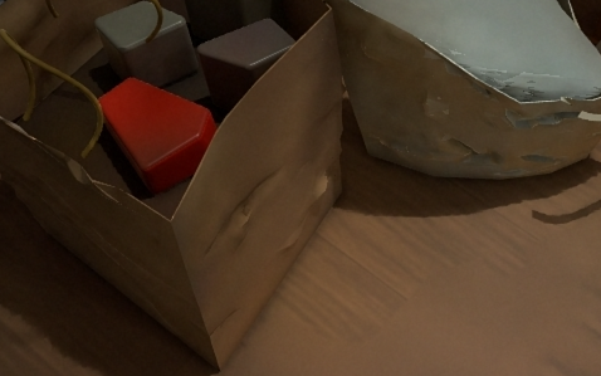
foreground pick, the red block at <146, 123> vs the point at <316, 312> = red block at <146, 123>
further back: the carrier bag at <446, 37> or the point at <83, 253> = point at <83, 253>
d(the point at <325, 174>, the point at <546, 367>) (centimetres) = 31
